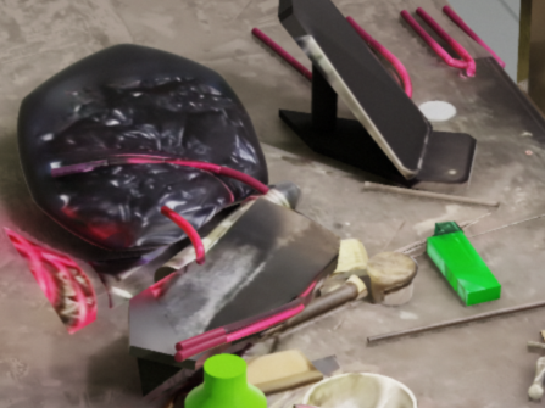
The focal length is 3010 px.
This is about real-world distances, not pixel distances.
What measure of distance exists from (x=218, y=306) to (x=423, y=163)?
0.27 metres

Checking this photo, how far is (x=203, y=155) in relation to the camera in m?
1.98

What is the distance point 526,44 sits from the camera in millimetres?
2314

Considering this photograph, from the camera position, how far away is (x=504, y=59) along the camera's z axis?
3.62 meters

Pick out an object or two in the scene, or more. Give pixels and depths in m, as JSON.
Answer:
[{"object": "black rectangular panel", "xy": [320, 28], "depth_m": 1.986}, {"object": "round tan knob", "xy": [388, 286], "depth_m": 1.885}, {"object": "green container", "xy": [215, 407], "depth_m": 1.665}, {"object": "green lighter", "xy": [465, 266], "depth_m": 1.911}]

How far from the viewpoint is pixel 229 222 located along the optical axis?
192.8cm

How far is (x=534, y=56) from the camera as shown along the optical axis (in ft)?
7.60

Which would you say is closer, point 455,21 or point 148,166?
point 148,166

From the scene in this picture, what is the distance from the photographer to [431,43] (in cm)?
218.0

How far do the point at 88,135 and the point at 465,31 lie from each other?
0.35 m

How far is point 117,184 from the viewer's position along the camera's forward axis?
6.384 feet

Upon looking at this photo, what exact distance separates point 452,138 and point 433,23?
170 mm

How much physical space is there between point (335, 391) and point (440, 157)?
0.996 ft

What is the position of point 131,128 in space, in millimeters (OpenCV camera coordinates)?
(-94, -50, 2001)

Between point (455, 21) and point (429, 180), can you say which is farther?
point (455, 21)

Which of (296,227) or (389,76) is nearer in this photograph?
(296,227)

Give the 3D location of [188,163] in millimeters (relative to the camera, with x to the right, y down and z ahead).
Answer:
(-55, -26, 1968)

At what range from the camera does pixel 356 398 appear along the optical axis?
5.851 ft
